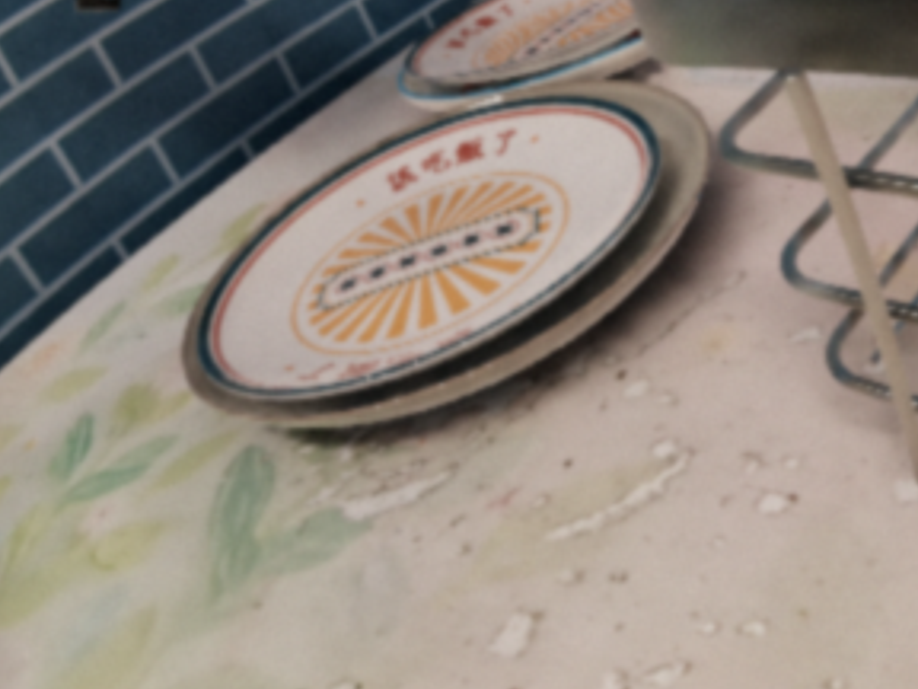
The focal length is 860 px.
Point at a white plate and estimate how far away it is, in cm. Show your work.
Location: (524, 177)
Edges: (200, 360), (656, 132)
Span in pixels = √((656 - 200)² + (360 - 132)²) = 510 px
Real span ≈ 17.9 cm
Depth = focal length × real span / span in pixels = 860 × 17.9 / 510 = 30.2 cm
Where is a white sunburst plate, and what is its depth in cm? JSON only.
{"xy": [524, 33], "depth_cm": 47.6}
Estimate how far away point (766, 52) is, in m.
0.11
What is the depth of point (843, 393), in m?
0.19
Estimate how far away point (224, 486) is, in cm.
27.5
